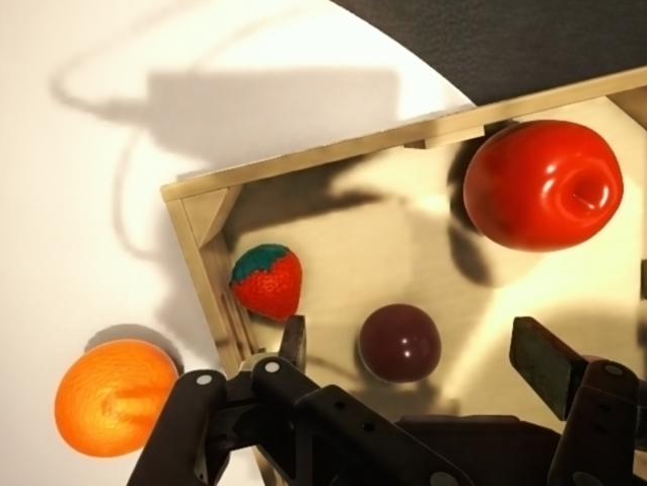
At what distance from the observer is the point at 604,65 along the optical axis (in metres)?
0.915

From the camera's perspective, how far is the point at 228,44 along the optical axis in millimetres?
223

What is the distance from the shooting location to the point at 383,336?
0.226 m

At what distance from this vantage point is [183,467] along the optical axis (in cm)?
7.4

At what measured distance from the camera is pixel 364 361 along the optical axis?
0.238 meters

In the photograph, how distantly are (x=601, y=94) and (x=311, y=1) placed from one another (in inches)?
6.43

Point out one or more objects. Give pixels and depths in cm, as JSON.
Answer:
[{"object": "large red fruit", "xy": [518, 176], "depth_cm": 18.0}, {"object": "orange", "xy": [112, 397], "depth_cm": 21.3}, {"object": "dark purple plum", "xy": [410, 336], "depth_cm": 22.1}, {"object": "small red strawberry", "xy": [273, 273], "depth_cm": 21.9}]

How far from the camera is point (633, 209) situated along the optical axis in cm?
24.9

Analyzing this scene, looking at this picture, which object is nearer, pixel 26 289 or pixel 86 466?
pixel 26 289

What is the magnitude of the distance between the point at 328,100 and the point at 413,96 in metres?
0.053

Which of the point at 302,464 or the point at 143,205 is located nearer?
the point at 302,464

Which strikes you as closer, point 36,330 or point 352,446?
point 352,446

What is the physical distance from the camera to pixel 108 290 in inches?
10.32

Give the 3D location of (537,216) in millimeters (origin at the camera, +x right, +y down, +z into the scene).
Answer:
(104, -13, 179)

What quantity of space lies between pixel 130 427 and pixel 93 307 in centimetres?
9.4

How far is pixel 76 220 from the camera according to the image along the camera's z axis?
0.816 ft

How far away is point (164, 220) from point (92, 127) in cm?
7.1

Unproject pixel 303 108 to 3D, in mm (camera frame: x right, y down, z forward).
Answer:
(-12, -85, 233)
